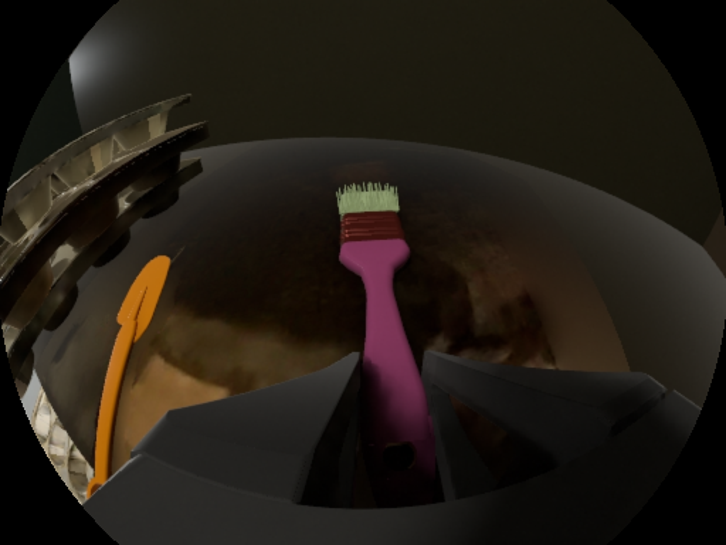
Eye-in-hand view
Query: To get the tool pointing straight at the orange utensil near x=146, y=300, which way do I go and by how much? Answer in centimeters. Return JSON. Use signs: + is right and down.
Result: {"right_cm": -14.7, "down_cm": -1.3}
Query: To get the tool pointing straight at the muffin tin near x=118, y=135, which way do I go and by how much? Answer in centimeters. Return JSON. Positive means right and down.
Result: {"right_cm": -26.2, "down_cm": -16.4}
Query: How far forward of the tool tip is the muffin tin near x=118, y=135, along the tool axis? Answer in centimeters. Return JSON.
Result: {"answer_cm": 8.2}
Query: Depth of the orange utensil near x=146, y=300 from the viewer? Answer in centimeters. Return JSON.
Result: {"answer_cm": 11.7}
